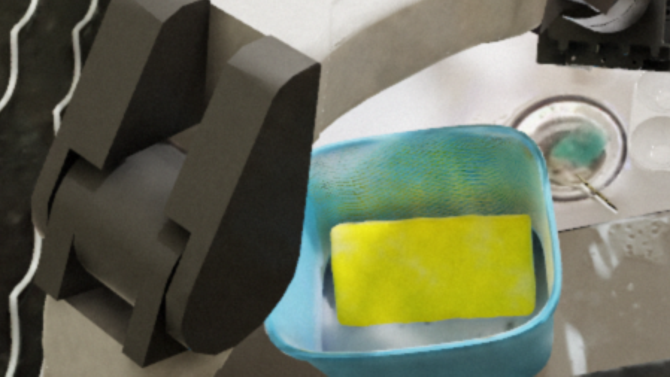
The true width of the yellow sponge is 6.2 cm.
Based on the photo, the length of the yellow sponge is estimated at 12.2 cm.
